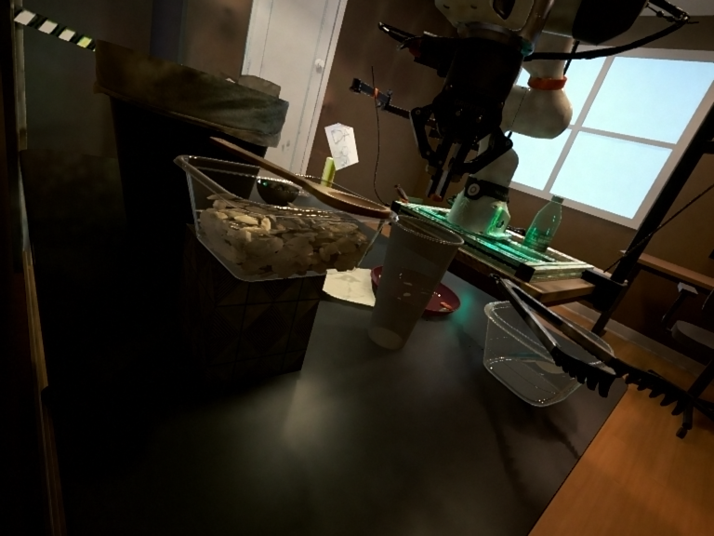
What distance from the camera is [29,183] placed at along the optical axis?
0.669 m

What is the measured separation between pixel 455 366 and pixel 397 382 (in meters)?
0.118

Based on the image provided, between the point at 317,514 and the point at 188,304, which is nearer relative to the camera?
the point at 317,514

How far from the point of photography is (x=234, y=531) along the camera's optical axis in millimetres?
239

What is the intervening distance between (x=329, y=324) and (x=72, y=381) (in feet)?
0.968

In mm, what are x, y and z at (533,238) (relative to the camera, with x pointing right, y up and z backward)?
(479, 80, -965)

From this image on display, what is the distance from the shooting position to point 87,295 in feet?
1.378

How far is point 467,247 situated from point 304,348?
0.692 m

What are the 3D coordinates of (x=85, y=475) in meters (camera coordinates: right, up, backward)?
(-0.187, -0.143, -0.244)

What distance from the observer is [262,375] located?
374mm

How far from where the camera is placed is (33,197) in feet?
2.033

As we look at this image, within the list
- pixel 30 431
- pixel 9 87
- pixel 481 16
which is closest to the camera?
pixel 481 16

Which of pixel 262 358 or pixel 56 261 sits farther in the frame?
pixel 56 261

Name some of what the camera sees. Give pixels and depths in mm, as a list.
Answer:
- tall frosted cup (426, 261): 432 mm
- wooden spoon (361, 208): 268 mm
- drink bottle (547, 226): 943 mm

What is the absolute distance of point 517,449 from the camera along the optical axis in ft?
1.282

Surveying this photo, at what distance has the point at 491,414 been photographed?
0.435 metres

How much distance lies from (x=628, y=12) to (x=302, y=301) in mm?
474

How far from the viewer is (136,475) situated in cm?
25.4
